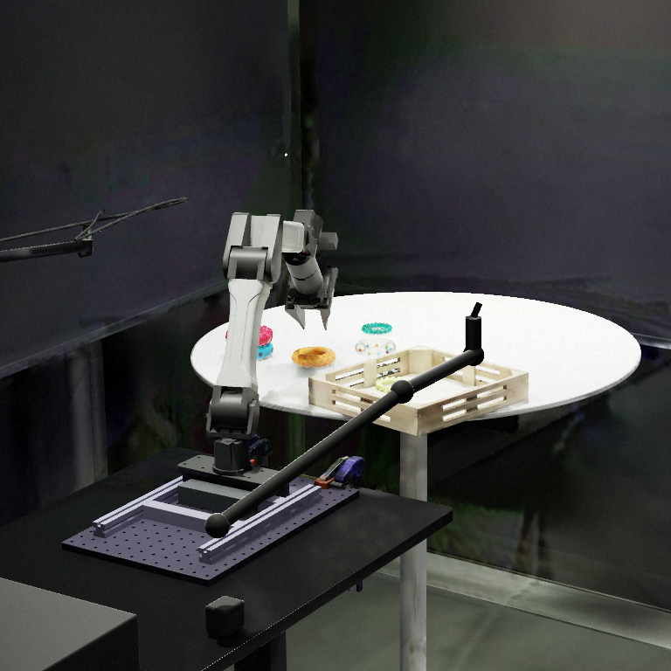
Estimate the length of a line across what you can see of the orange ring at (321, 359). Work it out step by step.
True size ≈ 8.9 cm
Opposite edges: (291, 356), (336, 356)
Apparent size = 336 - 291 = 45 px
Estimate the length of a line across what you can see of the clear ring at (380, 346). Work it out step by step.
True size ≈ 8.3 cm
Opposite edges: (354, 347), (395, 347)
Apparent size = 395 - 354 = 41 px
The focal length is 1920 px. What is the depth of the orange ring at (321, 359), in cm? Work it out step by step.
Depth = focal length · true size / apparent size = 1920 · 8.9 / 45 = 379.7 cm
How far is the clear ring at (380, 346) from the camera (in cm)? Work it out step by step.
Depth = focal length · true size / apparent size = 1920 · 8.3 / 41 = 388.7 cm
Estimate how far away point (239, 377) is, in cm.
334.9
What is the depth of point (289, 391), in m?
3.671
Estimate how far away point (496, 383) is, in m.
3.518
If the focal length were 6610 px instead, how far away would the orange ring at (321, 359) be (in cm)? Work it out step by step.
Depth = focal length · true size / apparent size = 6610 · 8.9 / 45 = 1307.3 cm
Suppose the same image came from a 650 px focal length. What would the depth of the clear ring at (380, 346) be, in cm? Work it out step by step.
Depth = focal length · true size / apparent size = 650 · 8.3 / 41 = 131.6 cm
